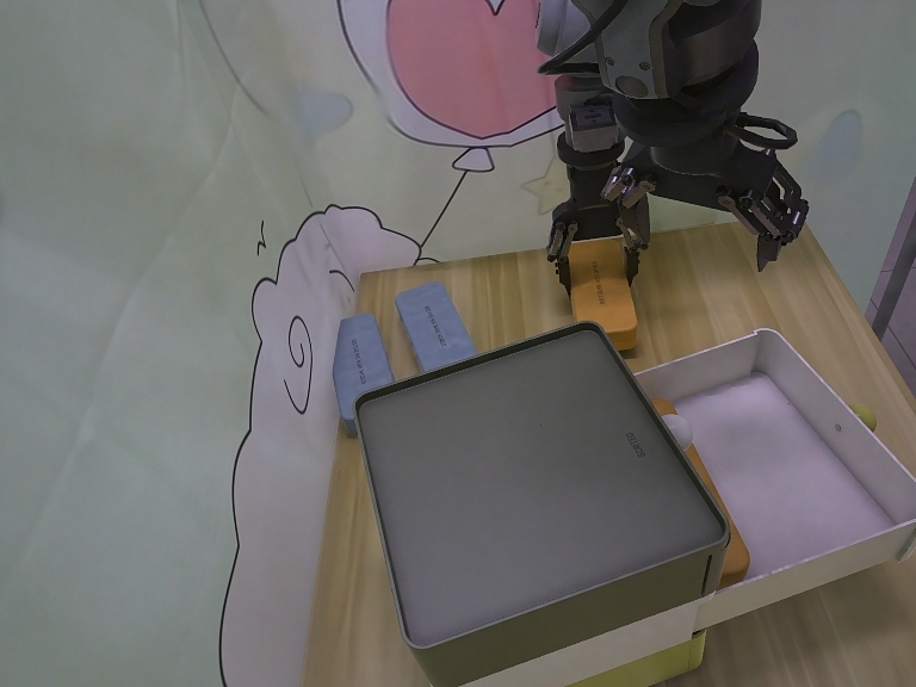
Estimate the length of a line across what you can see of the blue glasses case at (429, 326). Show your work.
Real span ~ 6.7 cm
Edges: (407, 336), (459, 315)
Apparent span = sqrt((459 - 407)**2 + (336 - 315)**2) = 56 px
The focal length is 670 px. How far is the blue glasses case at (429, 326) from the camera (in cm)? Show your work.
Depth = focal length * real span / apparent span = 670 * 6.7 / 56 = 80.2 cm
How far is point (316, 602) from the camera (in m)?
0.62
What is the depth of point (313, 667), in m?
0.58
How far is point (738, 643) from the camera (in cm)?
54.0
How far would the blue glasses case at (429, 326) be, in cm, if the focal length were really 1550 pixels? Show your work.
Depth = focal length * real span / apparent span = 1550 * 6.7 / 56 = 185.4 cm
